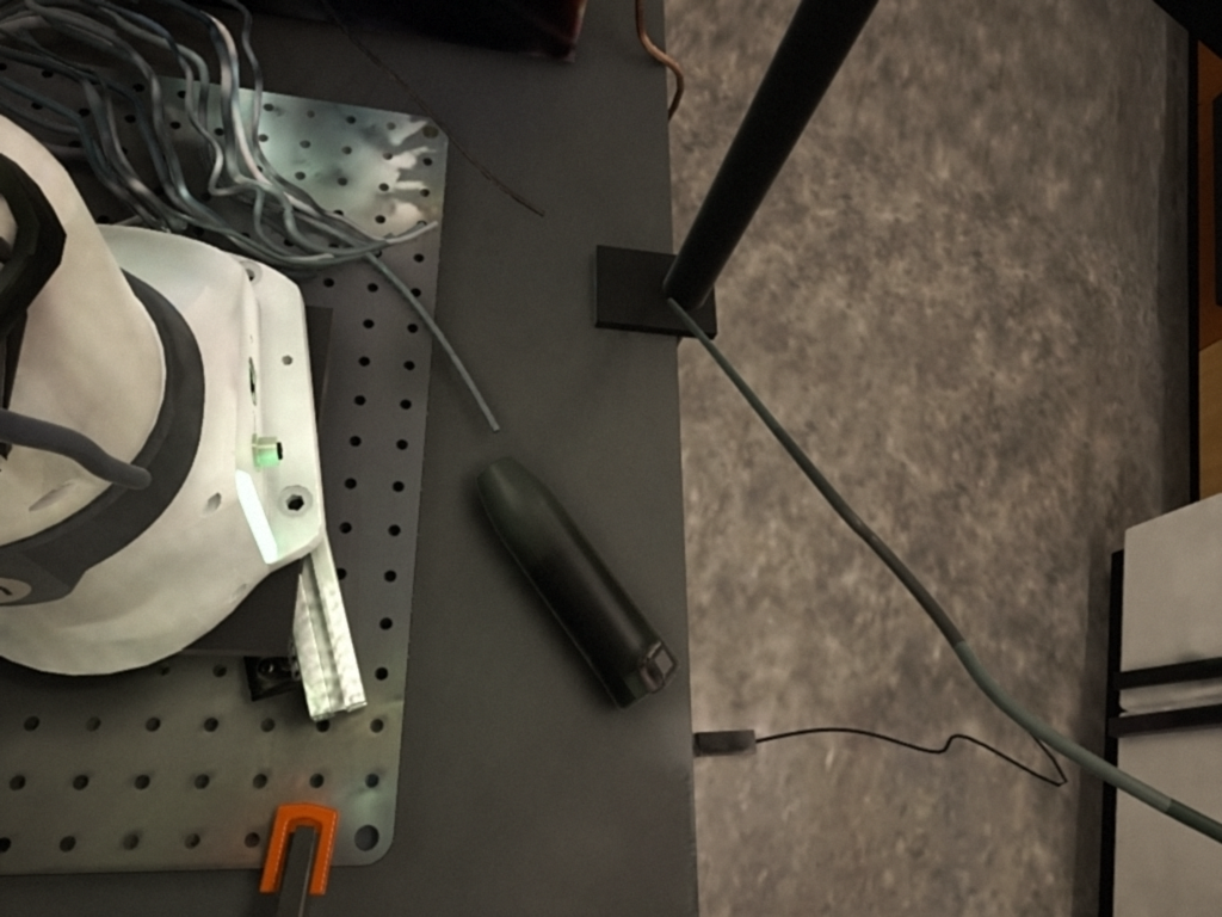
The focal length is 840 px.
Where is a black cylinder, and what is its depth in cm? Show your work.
Position in the image: (619, 651)
Endpoints: (494, 461), (655, 693)
Size in the image = √((655 − 494)² + (693 − 461)²) = 282 px
True size ≈ 15.0 cm
Distance = focal length × true size ÷ size in the image = 840 × 15.0 ÷ 282 = 44.7 cm
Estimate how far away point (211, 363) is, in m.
0.339
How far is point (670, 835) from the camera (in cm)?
43.9
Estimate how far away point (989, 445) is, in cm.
159.4
